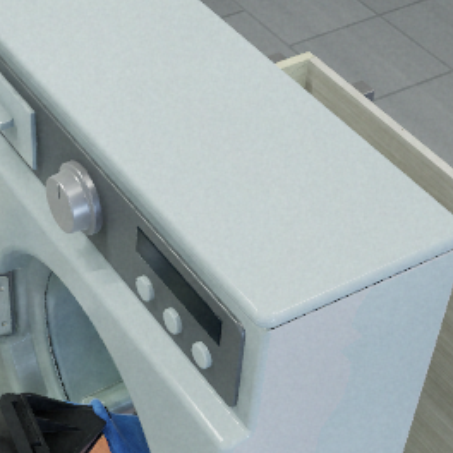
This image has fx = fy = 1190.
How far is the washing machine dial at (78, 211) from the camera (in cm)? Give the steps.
Actual span ~ 4.5 cm
Edge pixels: (59, 171), (90, 235)
Apparent span = sqrt((90 - 59)**2 + (235 - 171)**2) = 71 px
Distance from the camera = focal length * actual span / apparent span = 1190 * 4.5 / 71 = 75.4 cm
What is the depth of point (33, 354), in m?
1.032
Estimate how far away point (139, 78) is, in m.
0.766
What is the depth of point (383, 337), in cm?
68.7
